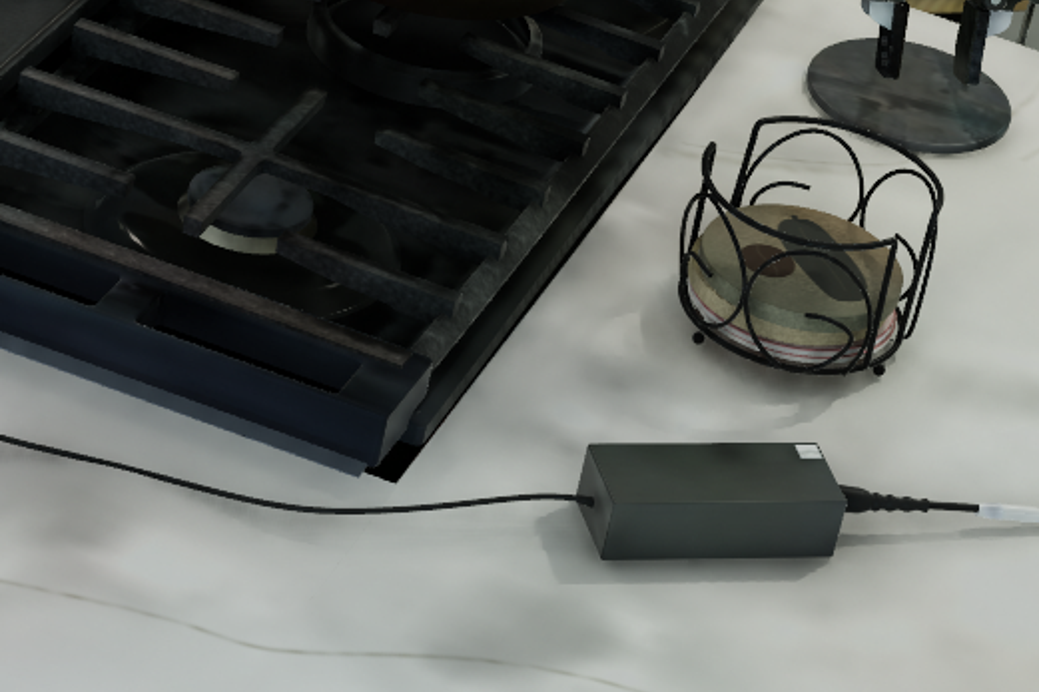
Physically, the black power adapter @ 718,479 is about 0.4 ft in length.
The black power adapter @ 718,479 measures 0.2 ft across.
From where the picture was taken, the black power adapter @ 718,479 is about 6.7 ft away.
